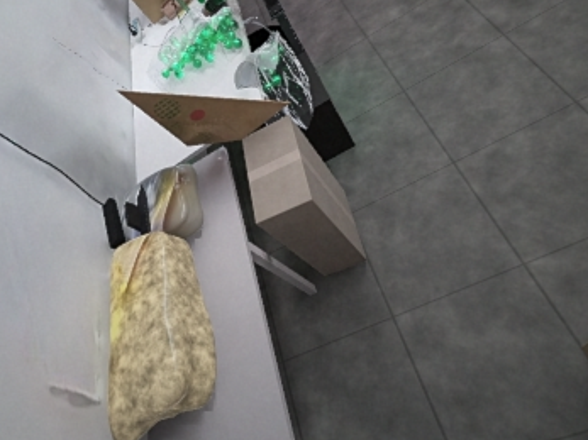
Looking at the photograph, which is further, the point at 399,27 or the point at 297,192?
the point at 399,27

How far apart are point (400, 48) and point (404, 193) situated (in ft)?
3.47

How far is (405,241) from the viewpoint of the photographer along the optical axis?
1927 mm

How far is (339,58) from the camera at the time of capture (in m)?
2.65

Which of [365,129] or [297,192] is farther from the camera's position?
[365,129]

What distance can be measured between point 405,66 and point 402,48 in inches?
6.58

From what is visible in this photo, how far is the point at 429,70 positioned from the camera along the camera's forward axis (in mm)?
2278

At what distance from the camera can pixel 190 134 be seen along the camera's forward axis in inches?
62.20

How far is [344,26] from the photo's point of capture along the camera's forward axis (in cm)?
276.3

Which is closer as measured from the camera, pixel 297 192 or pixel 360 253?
pixel 297 192

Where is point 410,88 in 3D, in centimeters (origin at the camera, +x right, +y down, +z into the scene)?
(69.9, -78.7, 228.3)

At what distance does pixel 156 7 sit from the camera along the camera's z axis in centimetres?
241.1

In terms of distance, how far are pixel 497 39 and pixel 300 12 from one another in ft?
5.14

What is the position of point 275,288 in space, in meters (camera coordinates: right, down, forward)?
(-0.105, 0.382, 2.142)

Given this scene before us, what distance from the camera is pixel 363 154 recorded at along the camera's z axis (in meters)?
2.24

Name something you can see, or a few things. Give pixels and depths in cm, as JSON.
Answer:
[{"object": "brown cardboard box", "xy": [331, 236], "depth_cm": 166.2}]

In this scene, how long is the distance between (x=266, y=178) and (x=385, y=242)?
0.78 metres

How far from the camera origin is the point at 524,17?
84.23 inches
